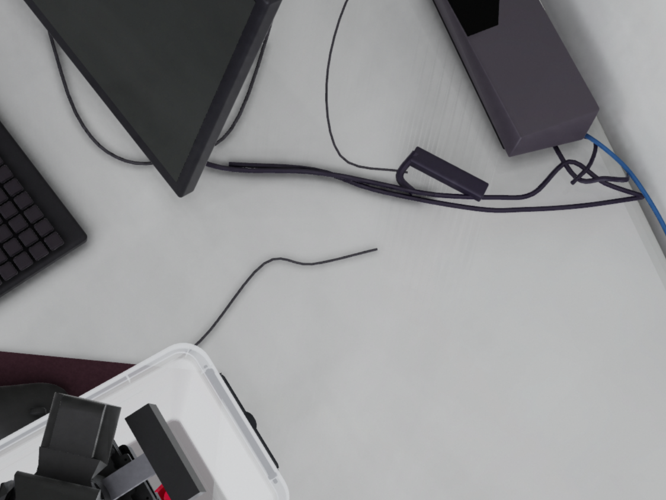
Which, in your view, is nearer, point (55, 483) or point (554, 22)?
point (55, 483)

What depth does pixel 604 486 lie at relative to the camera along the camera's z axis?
1.407 metres

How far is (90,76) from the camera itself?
1424 millimetres

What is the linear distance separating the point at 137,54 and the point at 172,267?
0.787 feet

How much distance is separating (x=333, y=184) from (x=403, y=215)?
3.47 inches

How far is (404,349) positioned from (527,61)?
374 mm

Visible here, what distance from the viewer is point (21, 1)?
151.1 cm

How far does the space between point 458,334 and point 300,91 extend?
0.341m

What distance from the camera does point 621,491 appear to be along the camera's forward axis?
1.407 m

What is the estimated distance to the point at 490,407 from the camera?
141.9 cm

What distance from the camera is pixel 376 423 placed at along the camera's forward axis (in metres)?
1.395

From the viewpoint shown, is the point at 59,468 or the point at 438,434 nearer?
the point at 59,468

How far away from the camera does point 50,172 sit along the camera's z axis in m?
1.442

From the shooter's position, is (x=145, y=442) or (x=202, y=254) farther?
(x=202, y=254)

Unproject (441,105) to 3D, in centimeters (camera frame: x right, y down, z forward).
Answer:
(12.9, -17.2, 154.2)

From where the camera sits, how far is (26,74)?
4.854 ft

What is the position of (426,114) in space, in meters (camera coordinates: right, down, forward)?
(0.110, -0.160, 1.535)
